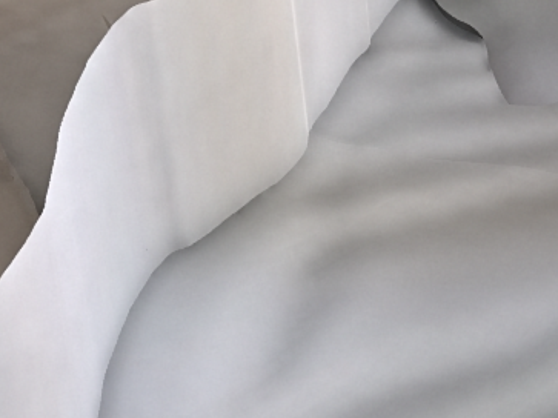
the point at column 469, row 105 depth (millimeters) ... 1224
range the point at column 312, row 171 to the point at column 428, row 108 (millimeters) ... 61
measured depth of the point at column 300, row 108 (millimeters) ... 1181
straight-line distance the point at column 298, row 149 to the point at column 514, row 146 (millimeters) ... 79
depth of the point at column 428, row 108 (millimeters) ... 1222
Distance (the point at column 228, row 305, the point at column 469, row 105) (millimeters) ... 155
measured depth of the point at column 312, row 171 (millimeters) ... 1186
